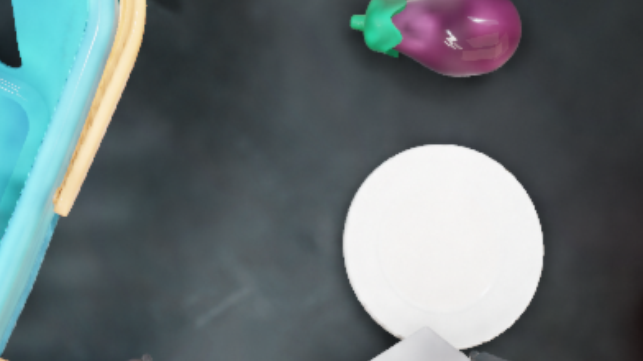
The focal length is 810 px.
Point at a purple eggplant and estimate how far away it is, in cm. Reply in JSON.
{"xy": [458, 38], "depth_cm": 37.0}
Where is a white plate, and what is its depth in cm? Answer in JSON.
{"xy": [419, 261], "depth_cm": 39.6}
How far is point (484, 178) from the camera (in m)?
0.399
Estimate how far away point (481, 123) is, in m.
0.409
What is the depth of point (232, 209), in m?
0.389
